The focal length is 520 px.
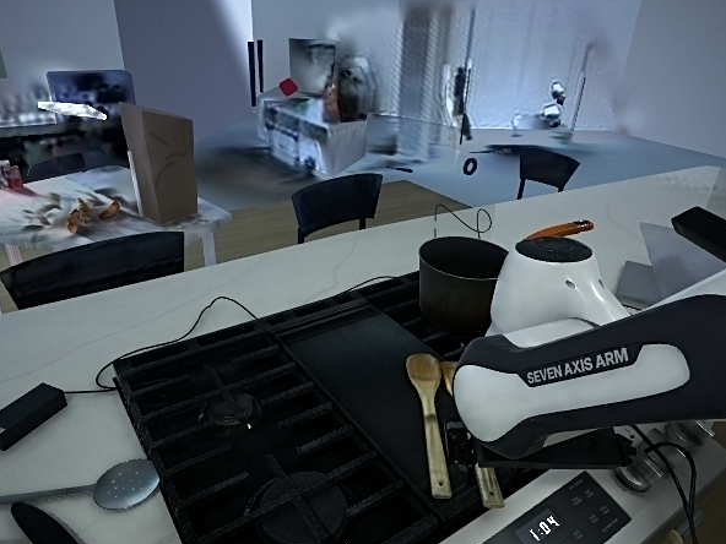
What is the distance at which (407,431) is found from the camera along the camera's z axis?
0.772 metres

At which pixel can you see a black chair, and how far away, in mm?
(343, 194), 1648 mm

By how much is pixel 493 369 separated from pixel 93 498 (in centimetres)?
56.7

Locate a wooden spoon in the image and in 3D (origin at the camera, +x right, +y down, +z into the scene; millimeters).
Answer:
(421, 371), at (99, 171, 887)

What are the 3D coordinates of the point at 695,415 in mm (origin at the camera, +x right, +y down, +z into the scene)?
(170, 74, 268)

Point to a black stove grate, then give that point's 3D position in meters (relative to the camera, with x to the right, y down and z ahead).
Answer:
[418,531], at (0.066, 0.309, 0.617)

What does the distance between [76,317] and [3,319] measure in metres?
0.144

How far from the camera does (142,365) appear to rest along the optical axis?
2.839 feet

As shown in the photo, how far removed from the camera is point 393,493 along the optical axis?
669 millimetres

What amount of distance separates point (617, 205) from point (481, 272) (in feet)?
3.291

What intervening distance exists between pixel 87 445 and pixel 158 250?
71.3 centimetres

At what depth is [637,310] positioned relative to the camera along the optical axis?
117.6cm

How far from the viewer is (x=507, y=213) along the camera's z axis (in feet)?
5.631

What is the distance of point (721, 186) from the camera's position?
2094 mm

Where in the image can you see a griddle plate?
[379,401]

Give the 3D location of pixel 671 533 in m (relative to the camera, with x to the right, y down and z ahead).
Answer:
(0.486, 0.413, 0.825)

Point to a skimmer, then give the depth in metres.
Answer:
(119, 495), 0.675 metres

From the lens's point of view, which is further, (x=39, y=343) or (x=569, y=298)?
(x=39, y=343)

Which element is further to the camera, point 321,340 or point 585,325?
point 321,340

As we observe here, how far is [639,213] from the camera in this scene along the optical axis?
176.6cm

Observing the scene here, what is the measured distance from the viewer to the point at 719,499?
1847mm

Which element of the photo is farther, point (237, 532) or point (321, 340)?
point (321, 340)
